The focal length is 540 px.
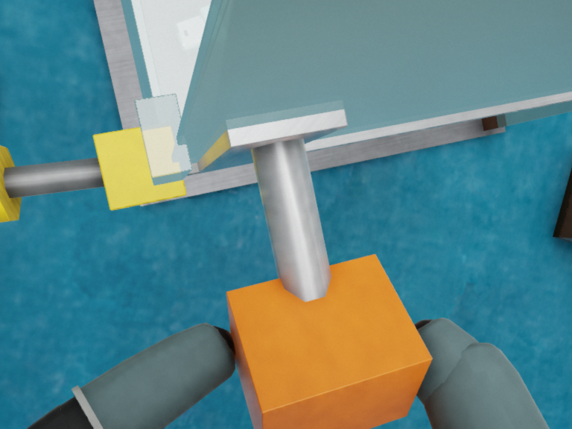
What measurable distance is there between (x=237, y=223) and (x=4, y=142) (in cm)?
15.8

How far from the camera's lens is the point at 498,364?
0.10 metres

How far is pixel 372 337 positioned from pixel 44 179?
0.10 metres

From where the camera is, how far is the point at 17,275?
354 mm

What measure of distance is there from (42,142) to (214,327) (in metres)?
0.29

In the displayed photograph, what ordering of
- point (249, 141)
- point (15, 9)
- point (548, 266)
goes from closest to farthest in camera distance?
point (249, 141) < point (15, 9) < point (548, 266)

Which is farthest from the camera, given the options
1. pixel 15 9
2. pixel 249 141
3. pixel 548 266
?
pixel 548 266

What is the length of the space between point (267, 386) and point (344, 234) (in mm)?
316

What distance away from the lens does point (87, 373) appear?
0.36 metres

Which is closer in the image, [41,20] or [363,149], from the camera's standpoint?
[41,20]

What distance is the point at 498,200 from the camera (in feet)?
1.42

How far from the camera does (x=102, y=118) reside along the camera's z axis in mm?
364

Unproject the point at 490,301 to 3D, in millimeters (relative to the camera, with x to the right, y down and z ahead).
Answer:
(167, 71, 433)

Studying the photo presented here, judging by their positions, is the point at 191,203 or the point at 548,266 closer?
the point at 191,203

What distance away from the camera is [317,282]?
10.4 cm

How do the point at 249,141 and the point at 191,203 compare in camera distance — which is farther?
the point at 191,203

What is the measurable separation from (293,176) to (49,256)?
0.30 metres

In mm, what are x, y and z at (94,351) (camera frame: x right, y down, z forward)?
(-128, 92, 365)

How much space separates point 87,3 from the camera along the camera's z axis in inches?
14.18

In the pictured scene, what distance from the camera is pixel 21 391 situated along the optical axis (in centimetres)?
35.5

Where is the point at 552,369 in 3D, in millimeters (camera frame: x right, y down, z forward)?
(226, 132, 448)

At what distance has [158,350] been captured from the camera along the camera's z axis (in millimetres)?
108

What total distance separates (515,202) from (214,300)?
0.839 feet
